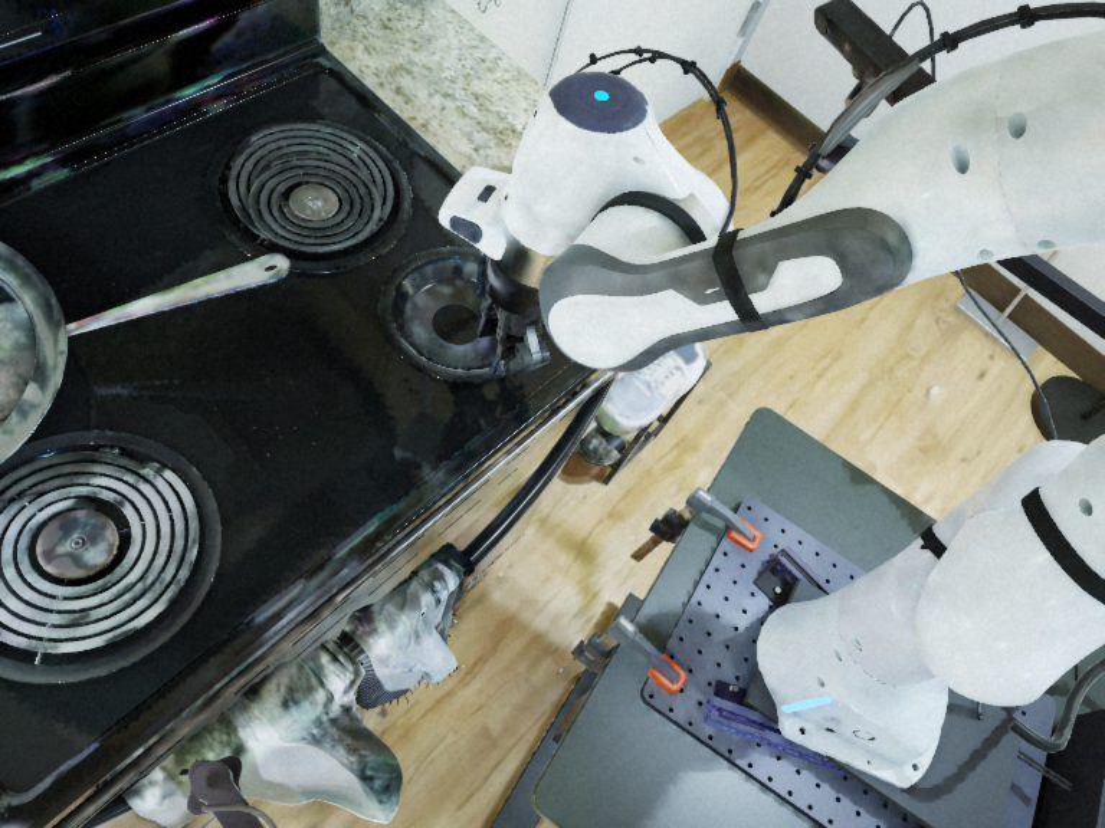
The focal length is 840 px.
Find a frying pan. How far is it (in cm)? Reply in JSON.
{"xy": [207, 286], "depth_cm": 78.0}
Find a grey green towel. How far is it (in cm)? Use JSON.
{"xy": [331, 755], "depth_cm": 80.8}
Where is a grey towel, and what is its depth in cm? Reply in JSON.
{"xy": [387, 627], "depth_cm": 81.4}
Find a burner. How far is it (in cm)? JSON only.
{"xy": [68, 544], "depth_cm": 72.2}
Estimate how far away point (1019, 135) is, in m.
0.429
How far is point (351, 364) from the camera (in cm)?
88.8
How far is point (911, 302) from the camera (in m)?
2.485
